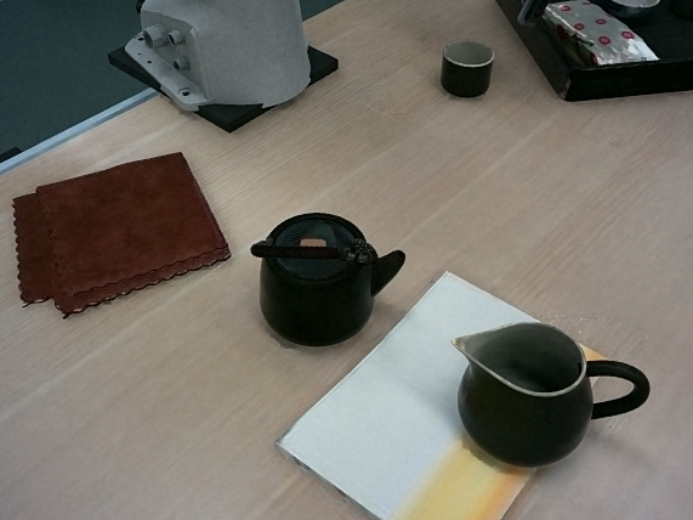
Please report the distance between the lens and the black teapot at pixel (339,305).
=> It's roughly 518 millimeters from the lens.
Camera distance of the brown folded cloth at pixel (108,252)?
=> Roughly 611 millimeters.
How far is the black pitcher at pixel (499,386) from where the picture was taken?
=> Roughly 442 millimeters.
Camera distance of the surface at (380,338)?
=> Somewhere near 557 millimeters.
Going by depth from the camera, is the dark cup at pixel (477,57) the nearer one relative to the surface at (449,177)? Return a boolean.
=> false
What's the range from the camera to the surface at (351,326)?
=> Somewhere near 538 millimeters.
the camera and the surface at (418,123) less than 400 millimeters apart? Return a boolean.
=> false
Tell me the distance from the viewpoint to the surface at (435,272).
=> The camera is 606 millimeters from the surface at (435,272).
